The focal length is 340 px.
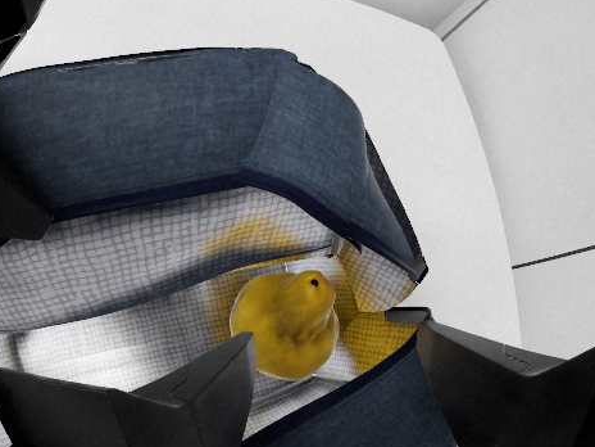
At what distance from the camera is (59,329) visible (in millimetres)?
188

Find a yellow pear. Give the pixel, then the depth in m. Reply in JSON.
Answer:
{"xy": [303, 325], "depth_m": 0.177}

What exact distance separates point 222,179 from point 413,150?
0.996 feet

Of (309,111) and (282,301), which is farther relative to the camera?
(282,301)

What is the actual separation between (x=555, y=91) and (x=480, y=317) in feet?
0.971

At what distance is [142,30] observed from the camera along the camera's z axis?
0.283m

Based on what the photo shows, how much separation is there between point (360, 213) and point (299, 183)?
0.031 meters

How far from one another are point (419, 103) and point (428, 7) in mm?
214

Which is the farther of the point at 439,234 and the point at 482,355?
the point at 439,234

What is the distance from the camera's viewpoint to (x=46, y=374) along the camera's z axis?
0.175 m

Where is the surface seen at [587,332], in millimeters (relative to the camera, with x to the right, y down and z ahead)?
(336, 120, 278)

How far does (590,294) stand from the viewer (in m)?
0.282

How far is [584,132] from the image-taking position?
0.289 m

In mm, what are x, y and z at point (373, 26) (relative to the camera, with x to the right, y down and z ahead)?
(106, -277, 417)

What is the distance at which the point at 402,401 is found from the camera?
11.0cm

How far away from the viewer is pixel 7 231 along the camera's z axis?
3.14 inches

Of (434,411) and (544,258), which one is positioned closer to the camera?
(434,411)

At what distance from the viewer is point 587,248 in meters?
0.289
